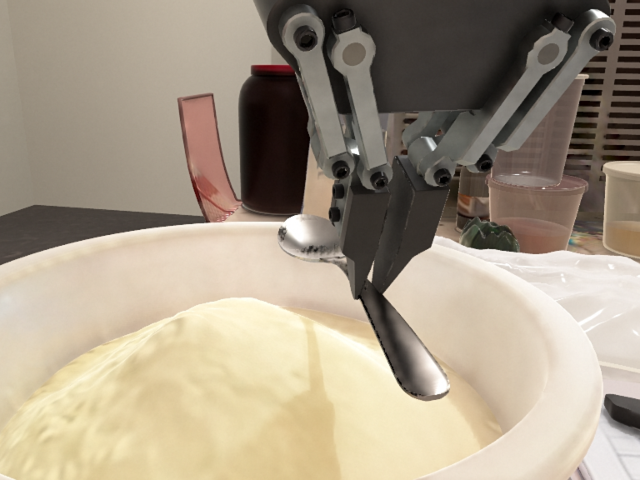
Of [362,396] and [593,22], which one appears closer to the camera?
[593,22]

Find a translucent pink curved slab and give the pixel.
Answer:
(209,161)

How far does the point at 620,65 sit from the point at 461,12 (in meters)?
0.769

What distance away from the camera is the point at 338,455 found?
0.652 feet

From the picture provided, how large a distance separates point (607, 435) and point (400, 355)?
0.218 metres

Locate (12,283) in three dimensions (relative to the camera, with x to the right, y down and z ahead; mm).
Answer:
(-142, 20, 260)

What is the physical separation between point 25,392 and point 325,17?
22.6 centimetres

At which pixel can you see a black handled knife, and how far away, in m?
[638,416], 0.336 m

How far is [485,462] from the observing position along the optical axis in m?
0.141

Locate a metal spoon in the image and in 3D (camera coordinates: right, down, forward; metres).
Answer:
(412,352), at (0.030, 0.037, 0.188)

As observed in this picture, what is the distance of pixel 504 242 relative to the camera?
25.43 inches

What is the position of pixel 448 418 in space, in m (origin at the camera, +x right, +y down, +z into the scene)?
(0.055, 0.077, 0.245)

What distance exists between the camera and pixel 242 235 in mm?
346

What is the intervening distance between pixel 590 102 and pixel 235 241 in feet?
2.192

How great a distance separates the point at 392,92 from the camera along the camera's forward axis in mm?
152

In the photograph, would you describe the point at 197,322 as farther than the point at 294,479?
Yes

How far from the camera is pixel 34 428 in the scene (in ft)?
0.702

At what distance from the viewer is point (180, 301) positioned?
1.119 ft

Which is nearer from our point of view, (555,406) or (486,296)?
(555,406)

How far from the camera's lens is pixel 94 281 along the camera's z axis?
0.306m
